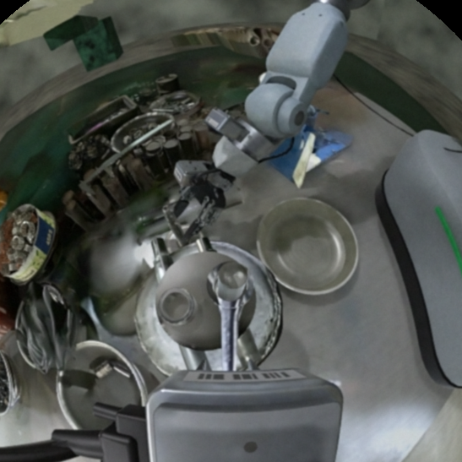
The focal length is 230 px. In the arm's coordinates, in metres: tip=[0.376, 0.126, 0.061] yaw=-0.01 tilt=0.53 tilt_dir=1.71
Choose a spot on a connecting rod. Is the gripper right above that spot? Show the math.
Connecting rod: at (230, 335)
Spot straight below the gripper: (227, 361)
Error right in the picture ≈ 0.003 m
Error up in the picture ≈ 0.023 m
Picture right, in the arm's axes = (cos(yaw), sin(yaw)) = (cos(-0.01), sin(-0.01)) = (1.000, -0.010)
Picture up, in the arm's axes = (-sin(yaw), cos(yaw)) = (0.010, 1.000)
Move = error right × picture right + error up × picture up = 0.003 × (1.000, -0.010) + 0.023 × (0.010, 1.000) = (0.003, 0.023) m
Goal = tip + move = (0.376, 0.126) + (0.003, 0.023) = (0.379, 0.149) m
Distance to move = √(0.003² + 0.023²) = 0.023 m
Lined up (within 0.02 m)? 0.023 ≥ 0.02, so no
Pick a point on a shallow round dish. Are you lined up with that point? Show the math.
Shallow round dish: at (312, 234)
Spot straight below the gripper: (227, 361)
Error right in the picture ≈ 0.182 m
Error up in the picture ≈ 0.256 m
Picture right, in the arm's axes = (cos(yaw), sin(yaw)) = (cos(-0.01), sin(-0.01)) = (1.000, -0.010)
Picture up, in the arm's axes = (-sin(yaw), cos(yaw)) = (0.010, 1.000)
Move = error right × picture right + error up × picture up = 0.182 × (1.000, -0.010) + 0.256 × (0.010, 1.000) = (0.185, 0.254) m
Goal = tip + move = (0.376, 0.126) + (0.185, 0.254) = (0.561, 0.380) m
Distance to move = √(0.185² + 0.254²) = 0.314 m
Lined up (within 0.02 m)? 0.314 ≥ 0.02, so no
